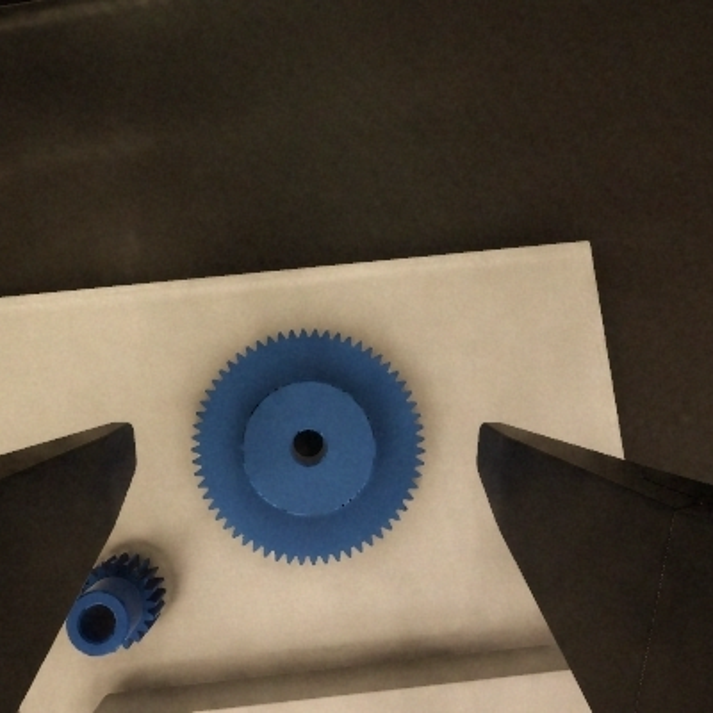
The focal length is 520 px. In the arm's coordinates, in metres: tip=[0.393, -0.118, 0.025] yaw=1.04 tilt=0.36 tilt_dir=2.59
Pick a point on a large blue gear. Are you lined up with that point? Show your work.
Large blue gear: at (273, 396)
Going straight down, the gripper lands at: (306, 438)
Error right in the image ≈ -0.008 m
Error up in the image ≈ 0.012 m
Image right, in the arm's axes = (cos(yaw), sin(yaw)) = (cos(1.04), sin(1.04)) = (0.506, 0.862)
Image up, in the arm's axes = (-sin(yaw), cos(yaw)) = (-0.862, 0.506)
Move = error right · image right + error up · image up = -0.008 · (0.506, 0.862) + 0.012 · (-0.862, 0.506) = (-0.014, -0.001) m
Goal = tip + move = (0.393, -0.118) + (-0.014, -0.001) = (0.379, -0.119) m
Distance to move = √((-0.014)² + (-0.001)²) = 0.014 m
Lined up (within 0.02 m)? 0.014 < 0.02, so yes
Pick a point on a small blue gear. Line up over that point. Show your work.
Small blue gear: at (134, 603)
Going straight down, the gripper lands at: (306, 438)
Error right in the image ≈ -0.042 m
Error up in the image ≈ -0.040 m
Image right, in the arm's axes = (cos(yaw), sin(yaw)) = (cos(1.04), sin(1.04)) = (0.506, 0.862)
Image up, in the arm's axes = (-sin(yaw), cos(yaw)) = (-0.862, 0.506)
Move = error right · image right + error up · image up = -0.042 · (0.506, 0.862) + (-0.040) · (-0.862, 0.506) = (0.013, -0.056) m
Goal = tip + move = (0.393, -0.118) + (0.013, -0.056) = (0.406, -0.174) m
Distance to move = √(0.013² + (-0.056)²) = 0.057 m
Lined up to begin with (within 0.02 m)? 0.057 ≥ 0.02, so no
